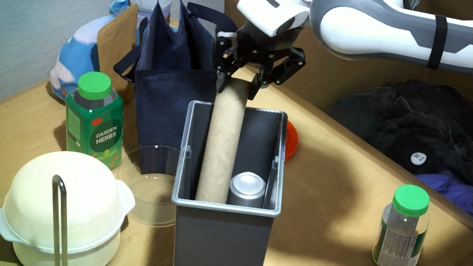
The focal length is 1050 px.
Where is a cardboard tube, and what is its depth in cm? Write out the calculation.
Pixel: (221, 138)
Edge pixels: (207, 137), (237, 144)
Size in pixels = √((237 - 207)² + (144 - 137)²) = 31 px
Real size ≈ 4.6 cm
Distance = focal length · real size / size in pixels = 1050 · 4.6 / 31 = 155.8 cm
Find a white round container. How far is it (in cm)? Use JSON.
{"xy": [87, 258], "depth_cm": 172.7}
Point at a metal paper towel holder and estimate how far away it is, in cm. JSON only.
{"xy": [56, 182], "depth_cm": 150.9}
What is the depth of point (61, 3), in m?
2.09
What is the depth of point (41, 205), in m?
1.68
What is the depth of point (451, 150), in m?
2.35
